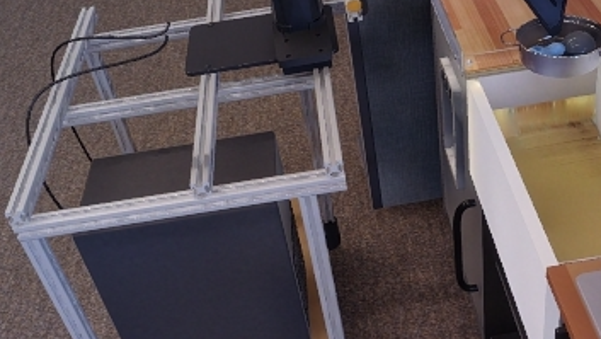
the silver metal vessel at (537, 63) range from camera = 81.7 centimetres
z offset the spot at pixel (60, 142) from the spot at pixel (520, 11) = 91.5 centimetres
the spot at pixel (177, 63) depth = 214.9 centimetres
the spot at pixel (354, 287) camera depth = 139.3 centimetres
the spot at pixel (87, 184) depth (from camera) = 101.3 centimetres
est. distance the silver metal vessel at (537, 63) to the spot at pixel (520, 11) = 22.5 centimetres
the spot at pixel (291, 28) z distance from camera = 100.9 centimetres
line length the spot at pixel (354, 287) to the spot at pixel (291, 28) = 55.9 centimetres
